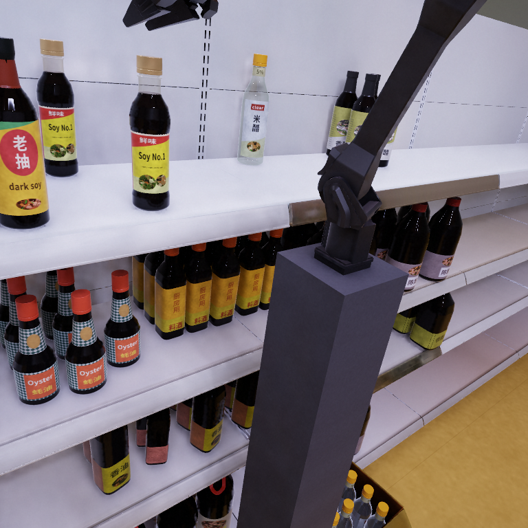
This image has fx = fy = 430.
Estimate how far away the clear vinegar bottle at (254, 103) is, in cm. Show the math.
Physical span ≈ 22.8 cm
Opposite edges: (248, 164), (259, 66)
Span in pixels = √((259 - 248)² + (164 - 66)²) = 99 px
Distance from the camera = focal length × physical span / span in pixels = 430 × 22.8 / 99 = 99.0 cm
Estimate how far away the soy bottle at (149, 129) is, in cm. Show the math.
Physical span ≈ 21.0 cm
Opposite edges: (149, 75), (149, 211)
Span in pixels = 211 - 75 = 136 px
Distance from the camera = focal length × physical span / span in pixels = 430 × 21.0 / 136 = 66.4 cm
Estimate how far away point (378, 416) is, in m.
1.78
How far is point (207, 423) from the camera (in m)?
1.05
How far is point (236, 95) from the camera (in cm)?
108.0
